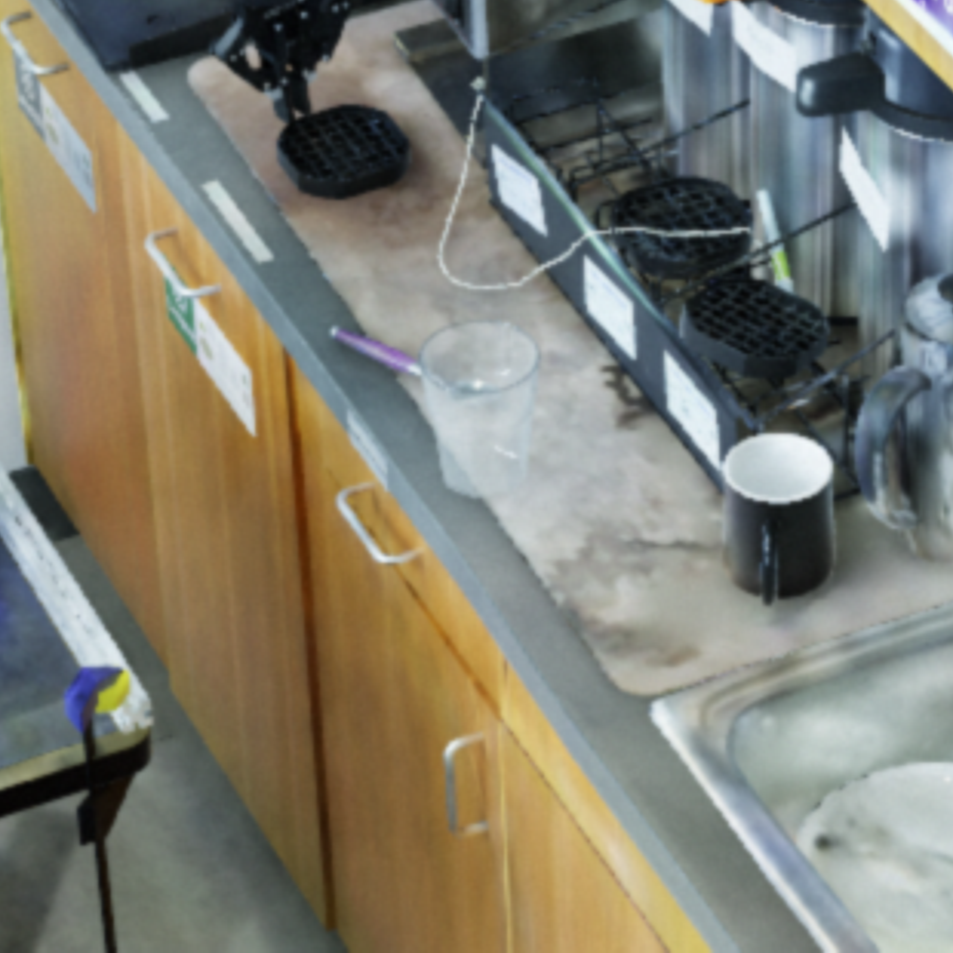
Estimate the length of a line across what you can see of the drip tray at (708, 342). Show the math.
True size ≈ 11.0 cm
Edges: (689, 298), (817, 356)
Apparent size = √((817 − 689)² + (356 − 298)²) = 141 px
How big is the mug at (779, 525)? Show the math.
True size ≈ 12.5 cm
Edges: (779, 434), (779, 599)
Apparent size = 599 − 434 = 165 px
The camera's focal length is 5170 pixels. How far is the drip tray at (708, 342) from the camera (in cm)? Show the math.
Distance = focal length × true size ÷ apparent size = 5170 × 11.0 ÷ 141 = 403.3 cm
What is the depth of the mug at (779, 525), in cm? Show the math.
Distance = focal length × true size ÷ apparent size = 5170 × 12.5 ÷ 165 = 391.7 cm
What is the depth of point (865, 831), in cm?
384.9
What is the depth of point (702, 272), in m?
4.075
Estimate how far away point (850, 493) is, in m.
3.977
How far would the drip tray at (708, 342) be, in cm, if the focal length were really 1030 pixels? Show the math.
Distance = focal length × true size ÷ apparent size = 1030 × 11.0 ÷ 141 = 80.4 cm
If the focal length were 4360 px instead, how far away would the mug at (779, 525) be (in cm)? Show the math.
Distance = focal length × true size ÷ apparent size = 4360 × 12.5 ÷ 165 = 330.3 cm
